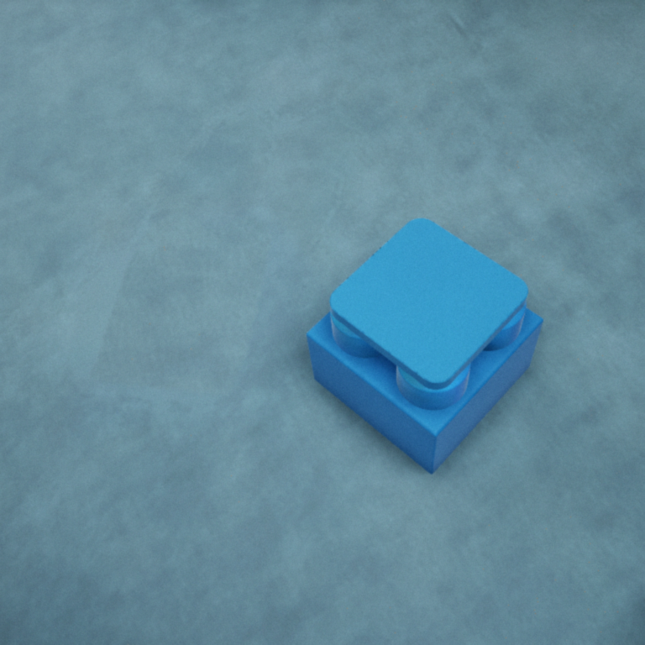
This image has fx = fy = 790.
Q: Can you measure the surface at x=47, y=199 to the blue toy brick @ x=435, y=322?
A) 0.407 metres
B) 0.224 metres
A: B) 0.224 metres
Q: What distance separates the blue toy brick @ x=435, y=322 from the camera?
A) 0.464 metres
B) 0.272 metres
C) 0.159 metres
A: B) 0.272 metres
Q: the depth at the surface at x=477, y=506?
A) 0.296 metres
B) 2.330 metres
C) 0.589 metres
D) 1.171 metres
A: A) 0.296 metres
Q: I'd like to know the distance between the surface at x=322, y=322 and the surface at x=32, y=218.
A) 0.290 metres
B) 0.107 metres
C) 0.476 metres
D) 0.176 metres
A: D) 0.176 metres
Q: i need the depth for the surface at x=47, y=199
A) 1.066 metres
B) 0.240 metres
C) 0.395 metres
D) 0.649 metres
A: C) 0.395 metres
Q: For this image, determine the depth of the surface at x=322, y=322.
A) 0.943 metres
B) 1.675 metres
C) 0.299 metres
D) 0.531 metres
A: C) 0.299 metres
Q: distance camera the surface at x=527, y=411
A) 0.653 metres
B) 0.315 metres
A: B) 0.315 metres
Q: At what distance from the camera does the surface at x=32, y=218 appear?
A) 0.240 metres
B) 0.631 metres
C) 0.389 metres
A: C) 0.389 metres
